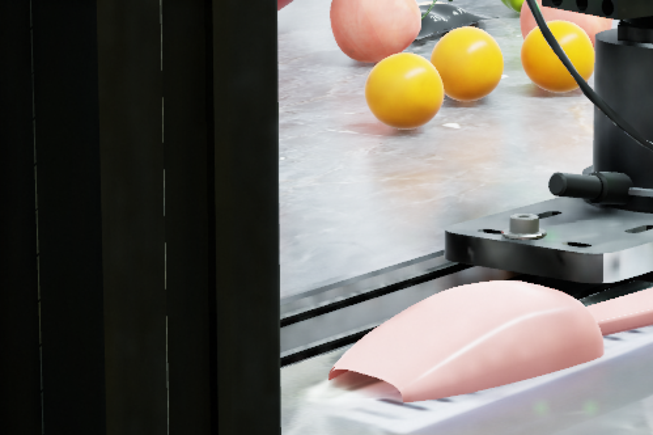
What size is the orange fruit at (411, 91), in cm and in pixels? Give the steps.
Actual span ≈ 3.3 cm
Opposite edges: (365, 91), (443, 91)
Span in the image = 443 - 365 = 78 px
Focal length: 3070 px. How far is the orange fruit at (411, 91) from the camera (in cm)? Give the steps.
Depth = focal length * actual span / span in the image = 3070 * 3.3 / 78 = 129.9 cm
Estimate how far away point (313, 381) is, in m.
0.917
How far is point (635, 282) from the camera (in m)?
1.035
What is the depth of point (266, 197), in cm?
46.4
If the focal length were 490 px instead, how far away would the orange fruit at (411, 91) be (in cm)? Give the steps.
Depth = focal length * actual span / span in the image = 490 * 3.3 / 78 = 20.7 cm
